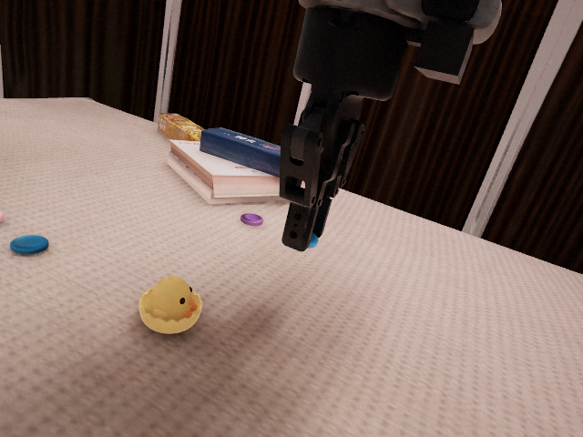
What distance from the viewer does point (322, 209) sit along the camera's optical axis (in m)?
0.339

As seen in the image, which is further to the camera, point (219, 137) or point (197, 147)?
point (197, 147)

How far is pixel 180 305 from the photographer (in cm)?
29.0

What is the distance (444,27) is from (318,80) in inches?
3.19

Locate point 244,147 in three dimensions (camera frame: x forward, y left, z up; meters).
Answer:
(0.591, 0.070, 0.107)

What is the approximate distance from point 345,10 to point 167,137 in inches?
24.96

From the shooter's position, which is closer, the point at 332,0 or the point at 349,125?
the point at 332,0

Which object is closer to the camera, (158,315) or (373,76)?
(373,76)

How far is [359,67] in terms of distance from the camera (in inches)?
9.98

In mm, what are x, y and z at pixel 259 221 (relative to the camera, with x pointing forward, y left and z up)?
(508, 42, -4)

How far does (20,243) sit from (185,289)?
16.8 cm

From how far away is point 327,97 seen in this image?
262mm

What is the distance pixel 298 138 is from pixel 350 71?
5.6 cm

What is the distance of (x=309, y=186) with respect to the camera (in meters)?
0.266

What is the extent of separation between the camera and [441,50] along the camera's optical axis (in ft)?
0.731

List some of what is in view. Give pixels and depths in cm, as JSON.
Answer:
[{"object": "dark blue long box", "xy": [252, 147], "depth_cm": 58.7}, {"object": "small yellow toy chick", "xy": [168, 289], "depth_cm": 28.7}, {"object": "flat rectangular block", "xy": [222, 182], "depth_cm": 53.9}]

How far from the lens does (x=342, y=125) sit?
0.923 ft

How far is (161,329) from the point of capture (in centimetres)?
28.6
